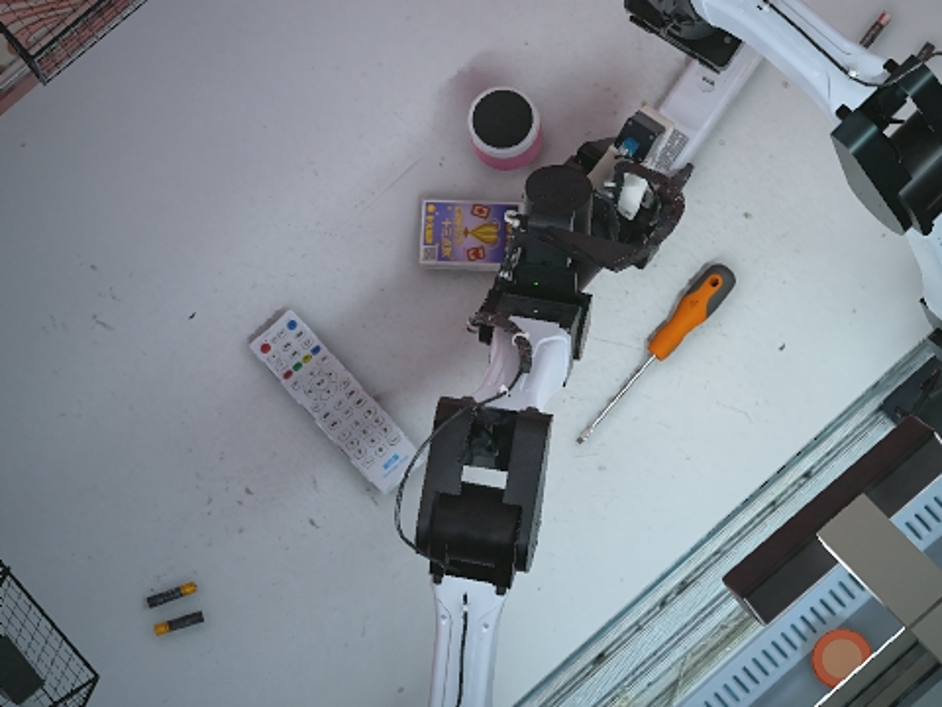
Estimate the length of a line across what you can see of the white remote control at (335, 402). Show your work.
Real size ~ 4.9 cm
Edges: (315, 421), (358, 382)
Apparent size = sqrt((358 - 315)**2 + (421 - 382)**2) = 58 px
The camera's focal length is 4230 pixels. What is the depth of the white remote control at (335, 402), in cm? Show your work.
Distance = focal length * real size / apparent size = 4230 * 4.9 / 58 = 357.4 cm
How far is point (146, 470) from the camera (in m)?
3.66
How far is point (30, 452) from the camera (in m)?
3.66
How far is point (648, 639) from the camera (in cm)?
360.7
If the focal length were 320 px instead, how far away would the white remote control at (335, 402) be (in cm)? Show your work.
Distance = focal length * real size / apparent size = 320 * 4.9 / 58 = 27.0 cm
